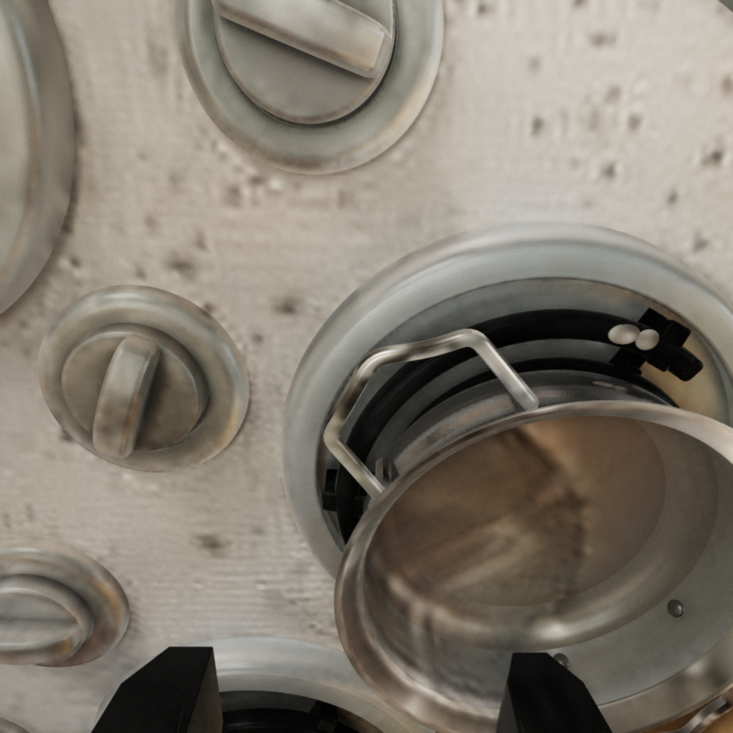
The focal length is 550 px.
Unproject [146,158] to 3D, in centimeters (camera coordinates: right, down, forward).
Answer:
(-5.0, -4.8, 12.6)

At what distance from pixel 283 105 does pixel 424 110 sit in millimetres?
32

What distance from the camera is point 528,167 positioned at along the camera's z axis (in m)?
0.13

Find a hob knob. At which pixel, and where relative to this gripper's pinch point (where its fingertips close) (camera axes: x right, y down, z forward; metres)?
(142, 408), offset (-0.054, -0.049, 0.036)

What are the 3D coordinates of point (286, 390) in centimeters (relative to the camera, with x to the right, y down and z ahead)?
(-2.2, 0.7, 15.1)

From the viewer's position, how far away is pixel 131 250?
0.441 ft

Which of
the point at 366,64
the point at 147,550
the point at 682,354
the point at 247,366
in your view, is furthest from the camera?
the point at 147,550

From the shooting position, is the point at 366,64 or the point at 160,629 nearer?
the point at 366,64

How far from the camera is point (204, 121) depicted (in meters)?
0.12

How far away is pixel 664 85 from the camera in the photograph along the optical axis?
11.9 cm

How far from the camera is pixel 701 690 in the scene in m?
0.13

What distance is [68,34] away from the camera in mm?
115

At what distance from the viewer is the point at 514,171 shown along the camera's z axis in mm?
127

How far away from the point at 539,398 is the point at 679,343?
43 millimetres

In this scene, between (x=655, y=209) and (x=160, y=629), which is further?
(x=160, y=629)

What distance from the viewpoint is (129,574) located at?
0.18 meters

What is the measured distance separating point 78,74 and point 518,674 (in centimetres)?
14.6

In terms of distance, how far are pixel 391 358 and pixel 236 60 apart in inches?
2.62
